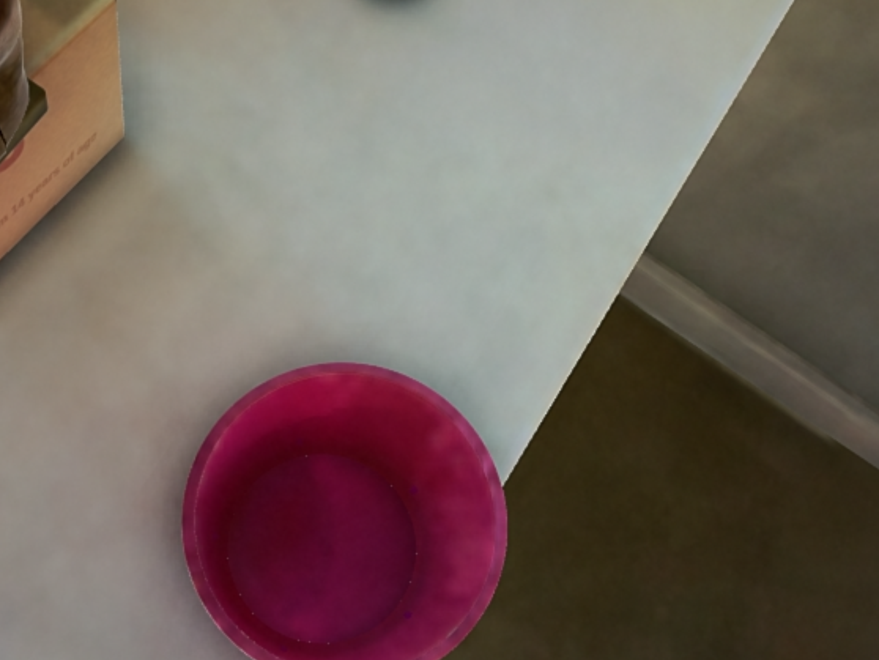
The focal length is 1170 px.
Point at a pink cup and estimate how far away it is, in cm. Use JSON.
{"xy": [309, 506], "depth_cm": 23.9}
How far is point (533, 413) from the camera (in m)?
0.261
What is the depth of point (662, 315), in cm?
151.2
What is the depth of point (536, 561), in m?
1.387
